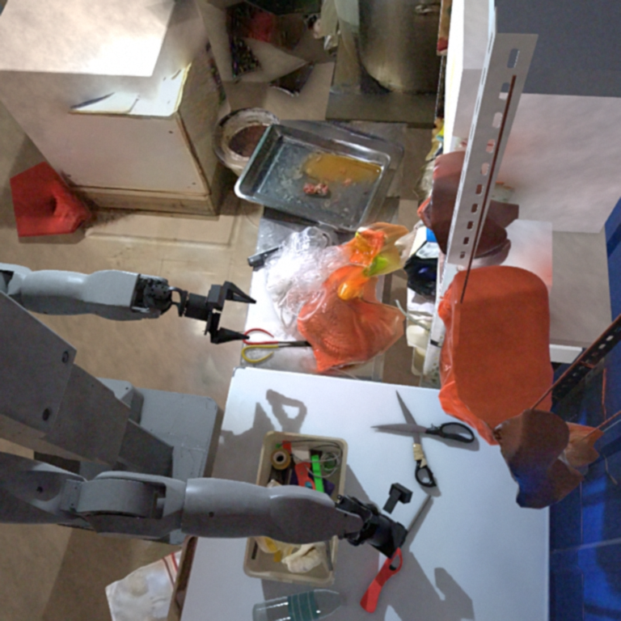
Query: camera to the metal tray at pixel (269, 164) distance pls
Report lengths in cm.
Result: 188 centimeters from the camera.
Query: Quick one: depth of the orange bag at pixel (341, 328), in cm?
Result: Roughly 152 centimeters from the viewpoint.
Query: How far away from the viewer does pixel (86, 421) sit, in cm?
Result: Estimated at 147 centimeters.
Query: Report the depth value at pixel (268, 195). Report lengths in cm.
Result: I'd say 184 centimeters.
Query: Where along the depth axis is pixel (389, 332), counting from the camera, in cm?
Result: Looks like 154 centimeters.
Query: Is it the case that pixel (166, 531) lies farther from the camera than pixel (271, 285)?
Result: no
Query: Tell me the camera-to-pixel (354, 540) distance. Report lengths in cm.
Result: 120 centimeters, roughly.
